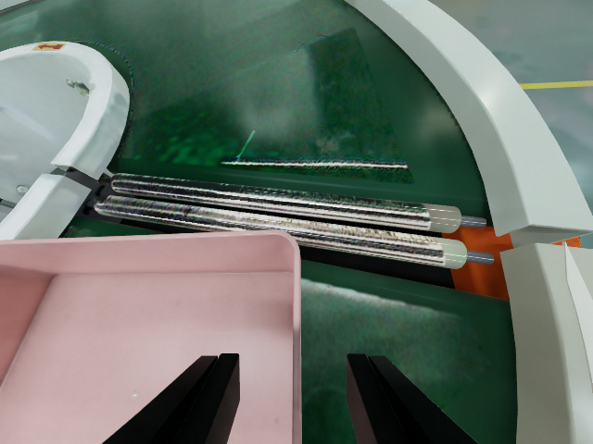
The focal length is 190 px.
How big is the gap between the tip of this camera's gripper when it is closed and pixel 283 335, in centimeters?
10.5

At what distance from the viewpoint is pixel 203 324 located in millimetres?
184

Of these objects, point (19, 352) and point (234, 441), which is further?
point (19, 352)

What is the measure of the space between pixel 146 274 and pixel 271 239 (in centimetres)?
18.4

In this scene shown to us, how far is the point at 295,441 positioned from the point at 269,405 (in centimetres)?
10.5

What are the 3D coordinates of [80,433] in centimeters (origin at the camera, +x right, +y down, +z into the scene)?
(-18.4, 18.0, 16.1)

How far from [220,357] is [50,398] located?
25.1 cm

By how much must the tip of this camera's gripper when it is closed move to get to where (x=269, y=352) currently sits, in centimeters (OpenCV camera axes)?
(-2.3, 5.9, 8.9)

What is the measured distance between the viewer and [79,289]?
21.2 centimetres

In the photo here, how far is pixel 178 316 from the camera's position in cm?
18.9

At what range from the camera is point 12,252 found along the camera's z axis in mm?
144

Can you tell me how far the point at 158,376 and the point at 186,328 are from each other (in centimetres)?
4.2

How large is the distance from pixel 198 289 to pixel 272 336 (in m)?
0.09

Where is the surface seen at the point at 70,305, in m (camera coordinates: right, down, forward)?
(-0.246, 0.091, 0.205)

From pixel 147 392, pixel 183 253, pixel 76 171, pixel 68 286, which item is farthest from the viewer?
pixel 76 171

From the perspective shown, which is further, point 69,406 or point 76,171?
point 76,171

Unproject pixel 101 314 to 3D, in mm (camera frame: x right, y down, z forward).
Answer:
(-205, 97, 198)

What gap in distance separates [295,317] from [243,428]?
139mm

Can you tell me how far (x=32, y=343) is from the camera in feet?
0.64

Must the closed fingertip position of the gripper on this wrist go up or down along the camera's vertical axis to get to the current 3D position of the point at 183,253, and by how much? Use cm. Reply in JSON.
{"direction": "up", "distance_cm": 3.4}

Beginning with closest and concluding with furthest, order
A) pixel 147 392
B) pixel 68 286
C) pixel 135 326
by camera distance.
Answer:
pixel 147 392
pixel 135 326
pixel 68 286

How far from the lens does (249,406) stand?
0.510ft

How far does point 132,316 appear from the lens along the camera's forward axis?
194mm

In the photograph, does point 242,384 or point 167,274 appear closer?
point 242,384

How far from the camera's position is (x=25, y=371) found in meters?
0.18

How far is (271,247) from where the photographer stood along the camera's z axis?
5.10 inches

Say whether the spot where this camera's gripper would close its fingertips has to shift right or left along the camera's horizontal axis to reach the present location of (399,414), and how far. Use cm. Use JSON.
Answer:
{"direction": "right", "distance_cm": 2.8}
